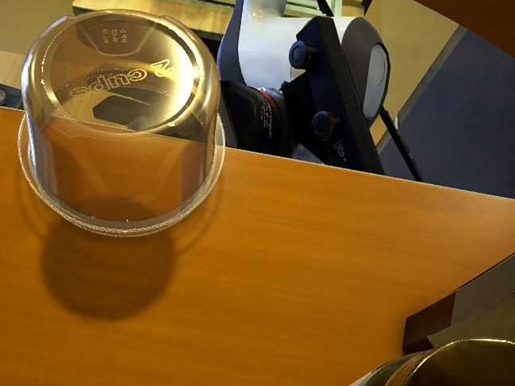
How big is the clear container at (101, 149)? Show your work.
Real span: about 11.7 cm
Edges: (121, 8), (121, 236)
Span in the image = 236 - 8 = 228 px
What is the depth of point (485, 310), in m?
0.233
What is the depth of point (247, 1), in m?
0.603
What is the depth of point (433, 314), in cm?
28.3
